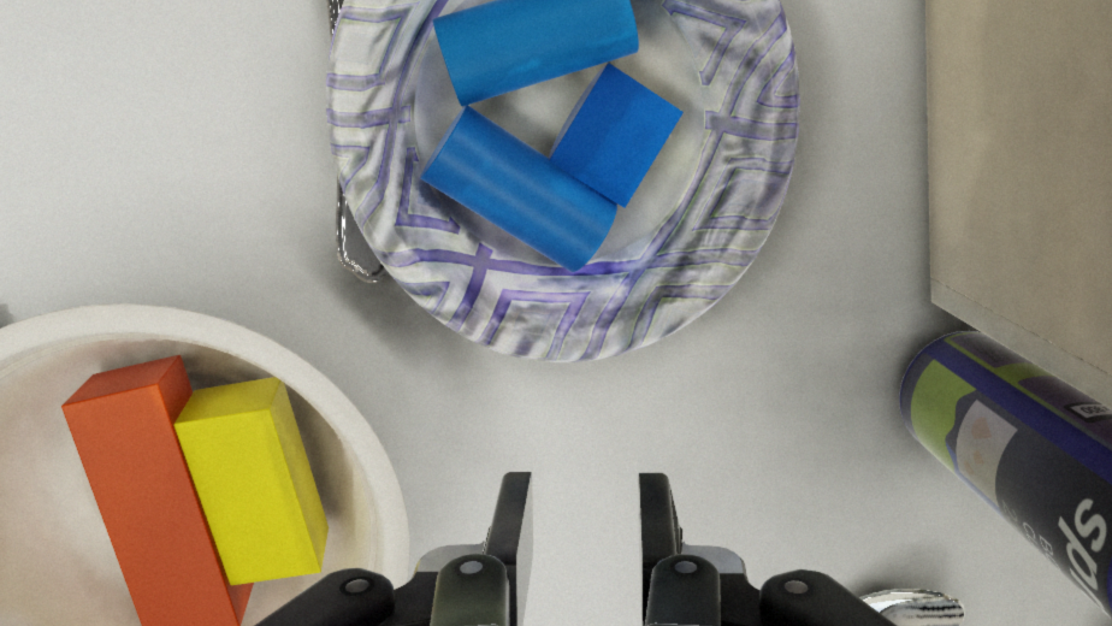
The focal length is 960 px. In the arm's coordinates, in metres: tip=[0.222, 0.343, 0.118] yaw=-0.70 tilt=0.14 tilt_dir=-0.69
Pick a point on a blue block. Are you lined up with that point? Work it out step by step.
Blue block: pixel (616, 165)
Going straight down, the gripper lands at: (552, 359)
Offset right in the image ≈ 0.024 m
Offset up in the image ≈ 0.060 m
Image right, in the arm's axes = (cos(yaw), sin(yaw)) = (cos(-0.70), sin(-0.70)) = (0.765, -0.644)
Image up, in the arm's axes = (-sin(yaw), cos(yaw)) = (0.644, 0.765)
Move = offset right * image right + offset up * image up = 0.024 * (0.765, -0.644) + 0.060 * (0.644, 0.765) = (0.057, 0.030) m
New position = tip + move = (0.222, 0.343) + (0.057, 0.030) = (0.279, 0.373) m
Distance to move = sqrt(0.057^2 + 0.030^2) = 0.064 m
Lined up (within 0.02 m)? 0.064 >= 0.02, so no
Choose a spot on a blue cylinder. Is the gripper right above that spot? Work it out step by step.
Blue cylinder: pixel (542, 24)
Going straight down, the gripper lands at: (552, 359)
Offset right in the image ≈ -0.001 m
Offset up in the image ≈ 0.105 m
Image right, in the arm's axes = (cos(yaw), sin(yaw)) = (cos(-0.70), sin(-0.70)) = (0.765, -0.644)
Image up, in the arm's axes = (-sin(yaw), cos(yaw)) = (0.644, 0.765)
Move = offset right * image right + offset up * image up = -0.001 * (0.765, -0.644) + 0.105 * (0.644, 0.765) = (0.067, 0.081) m
New position = tip + move = (0.222, 0.343) + (0.067, 0.081) = (0.289, 0.424) m
Distance to move = sqrt(0.067^2 + 0.081^2) = 0.105 m
Lined up (within 0.02 m)? 0.105 >= 0.02, so no
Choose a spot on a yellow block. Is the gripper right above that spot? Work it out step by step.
Yellow block: pixel (273, 531)
Going straight down, the gripper lands at: (552, 359)
Offset right in the image ≈ -0.093 m
Offset up in the image ≈ -0.053 m
Image right, in the arm's axes = (cos(yaw), sin(yaw)) = (cos(-0.70), sin(-0.70)) = (0.765, -0.644)
Image up, in the arm's axes = (-sin(yaw), cos(yaw)) = (0.644, 0.765)
Move = offset right * image right + offset up * image up = -0.093 * (0.765, -0.644) + (-0.053) * (0.644, 0.765) = (-0.105, 0.019) m
New position = tip + move = (0.222, 0.343) + (-0.105, 0.019) = (0.117, 0.362) m
Distance to move = sqrt((-0.105)^2 + 0.019^2) = 0.107 m
Lined up (within 0.02 m)? 0.107 >= 0.02, so no
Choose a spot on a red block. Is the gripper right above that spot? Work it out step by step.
Red block: pixel (148, 532)
Going straight down, the gripper lands at: (552, 359)
Offset right in the image ≈ -0.131 m
Offset up in the image ≈ -0.051 m
Image right, in the arm's axes = (cos(yaw), sin(yaw)) = (cos(-0.70), sin(-0.70)) = (0.765, -0.644)
Image up, in the arm's axes = (-sin(yaw), cos(yaw)) = (0.644, 0.765)
Move = offset right * image right + offset up * image up = -0.131 * (0.765, -0.644) + (-0.051) * (0.644, 0.765) = (-0.133, 0.045) m
New position = tip + move = (0.222, 0.343) + (-0.133, 0.045) = (0.089, 0.388) m
Distance to move = sqrt((-0.133)^2 + 0.045^2) = 0.140 m
Lined up (within 0.02 m)? 0.140 >= 0.02, so no
